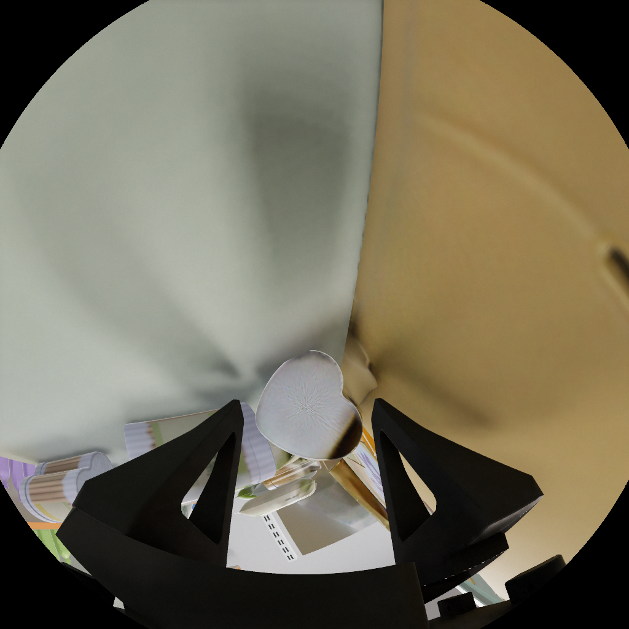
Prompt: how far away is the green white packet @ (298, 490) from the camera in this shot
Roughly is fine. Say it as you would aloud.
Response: Twenty-five centimetres

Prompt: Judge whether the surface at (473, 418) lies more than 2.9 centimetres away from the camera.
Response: Yes

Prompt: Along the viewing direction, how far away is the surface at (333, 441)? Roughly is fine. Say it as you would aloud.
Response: Ten centimetres

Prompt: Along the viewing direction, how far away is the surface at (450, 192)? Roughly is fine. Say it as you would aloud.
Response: Four centimetres

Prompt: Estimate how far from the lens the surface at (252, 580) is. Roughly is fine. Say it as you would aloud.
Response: Two centimetres

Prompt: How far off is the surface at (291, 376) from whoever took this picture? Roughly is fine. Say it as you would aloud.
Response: Eleven centimetres

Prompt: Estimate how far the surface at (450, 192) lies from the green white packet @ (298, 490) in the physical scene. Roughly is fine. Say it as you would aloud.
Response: Thirty-three centimetres

